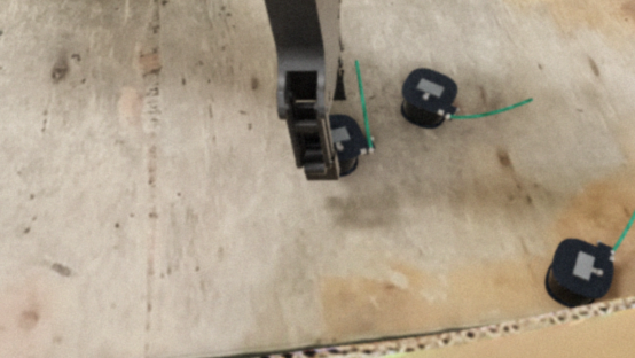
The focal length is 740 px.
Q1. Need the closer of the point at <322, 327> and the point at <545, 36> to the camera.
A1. The point at <322, 327>, I think.

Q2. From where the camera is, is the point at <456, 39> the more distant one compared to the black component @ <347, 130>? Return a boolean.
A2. true

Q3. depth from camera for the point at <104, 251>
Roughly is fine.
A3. That's 43 cm.

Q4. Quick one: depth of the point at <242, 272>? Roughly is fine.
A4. About 42 cm from the camera.

